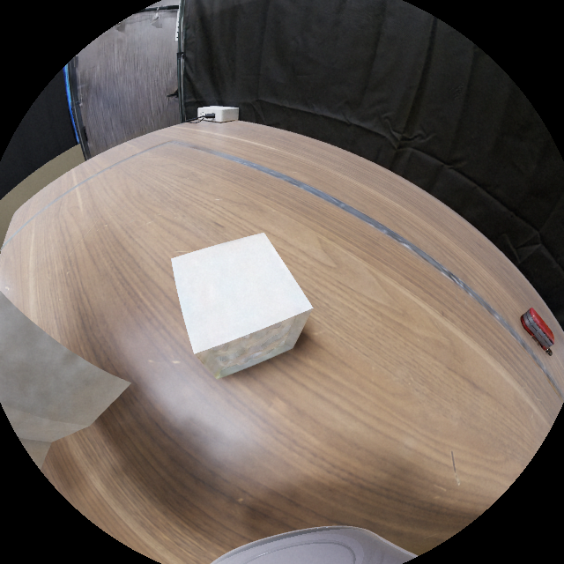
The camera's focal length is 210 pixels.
depth at the white cube at (237, 282) (meters): 0.093
farther item, the surface at (460, 366) vs the white power strip at (228, 114): white power strip at (228, 114)
3D distance between the white power strip at (228, 114) and the surface at (460, 366) (meters): 0.763
the surface at (186, 295) camera distance (meters): 0.085
the surface at (337, 149) vs the surface at (210, 412) closest: surface at (210, 412)
the surface at (337, 438) distance to camera (meters): 0.099
camera range to the surface at (365, 378) (meters): 0.124
the surface at (213, 463) distance from viewpoint (meters): 0.083
